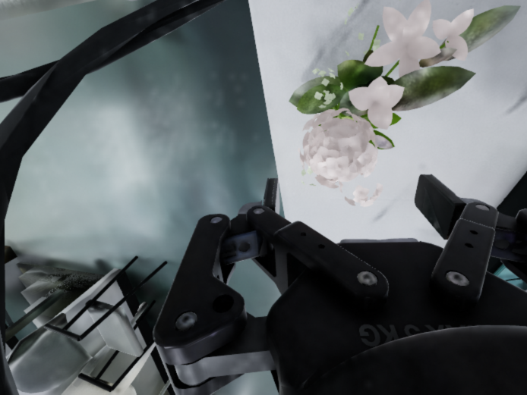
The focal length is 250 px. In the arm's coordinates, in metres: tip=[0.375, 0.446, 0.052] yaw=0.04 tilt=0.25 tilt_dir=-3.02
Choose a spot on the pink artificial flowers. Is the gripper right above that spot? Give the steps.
Pink artificial flowers: at (336, 159)
Where the gripper would land: (346, 160)
Gap right in the picture ≈ -0.008 m
Gap up in the picture ≈ 0.001 m
Picture right, in the arm's axes = (cos(yaw), sin(yaw)) = (cos(0.04), sin(0.04)) = (0.999, 0.040)
Picture up, in the arm's axes = (-sin(yaw), cos(yaw)) = (-0.040, 0.999)
Move = gap right × picture right + gap up × picture up = -0.008 × (0.999, 0.040) + 0.001 × (-0.040, 0.999) = (-0.008, 0.001) m
Goal = tip + move = (0.375, 0.446) + (-0.008, 0.001) = (0.367, 0.447) m
Distance to move = √((-0.008)² + 0.001²) = 0.008 m
Lined up (within 0.02 m)? 0.008 < 0.02, so yes
